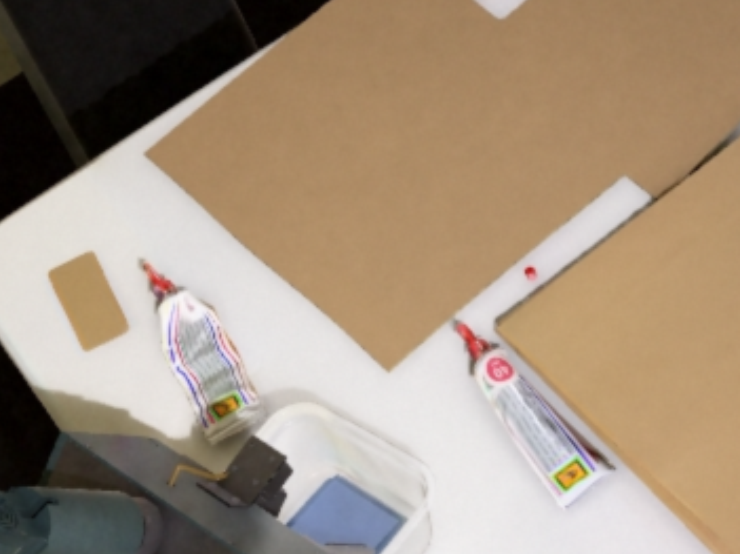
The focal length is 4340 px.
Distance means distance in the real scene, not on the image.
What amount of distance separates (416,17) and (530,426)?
0.334 metres

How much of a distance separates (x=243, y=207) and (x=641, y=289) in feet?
0.908

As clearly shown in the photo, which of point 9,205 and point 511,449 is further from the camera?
point 9,205

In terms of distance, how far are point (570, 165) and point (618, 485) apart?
232 mm

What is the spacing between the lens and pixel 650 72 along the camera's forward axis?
8.657 ft

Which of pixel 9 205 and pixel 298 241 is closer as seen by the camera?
pixel 298 241

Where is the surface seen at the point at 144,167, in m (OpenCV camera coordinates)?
(-0.141, -0.068, 2.712)

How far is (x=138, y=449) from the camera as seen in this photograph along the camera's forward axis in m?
2.420

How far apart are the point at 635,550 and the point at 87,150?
2.211ft

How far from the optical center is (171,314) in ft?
8.598

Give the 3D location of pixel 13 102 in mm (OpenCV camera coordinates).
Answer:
(-283, -139, 3448)

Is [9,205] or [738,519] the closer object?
[738,519]

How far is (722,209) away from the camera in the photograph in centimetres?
254.9

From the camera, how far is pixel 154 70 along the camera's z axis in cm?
294.7

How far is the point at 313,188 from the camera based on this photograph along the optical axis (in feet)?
8.730

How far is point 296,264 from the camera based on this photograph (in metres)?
2.631

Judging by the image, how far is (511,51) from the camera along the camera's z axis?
267.9 cm

